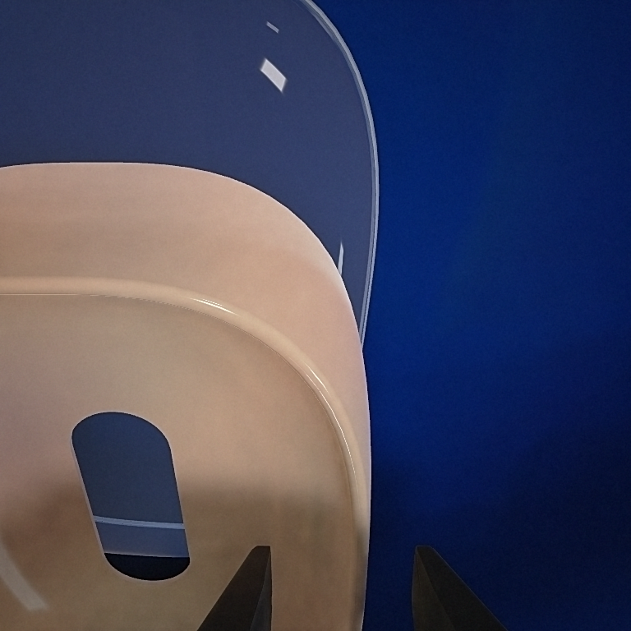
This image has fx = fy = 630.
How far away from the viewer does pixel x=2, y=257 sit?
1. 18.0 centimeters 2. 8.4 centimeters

2

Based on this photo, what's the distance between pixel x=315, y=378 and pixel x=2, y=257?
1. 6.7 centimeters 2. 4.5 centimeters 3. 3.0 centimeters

2

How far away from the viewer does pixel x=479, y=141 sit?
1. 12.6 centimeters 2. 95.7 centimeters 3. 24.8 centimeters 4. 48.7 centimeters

1

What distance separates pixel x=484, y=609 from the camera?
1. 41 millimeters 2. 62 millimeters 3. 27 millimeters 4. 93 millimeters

4

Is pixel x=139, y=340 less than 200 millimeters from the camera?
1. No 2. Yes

2

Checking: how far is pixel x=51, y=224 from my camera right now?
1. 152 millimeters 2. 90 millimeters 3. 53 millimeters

2

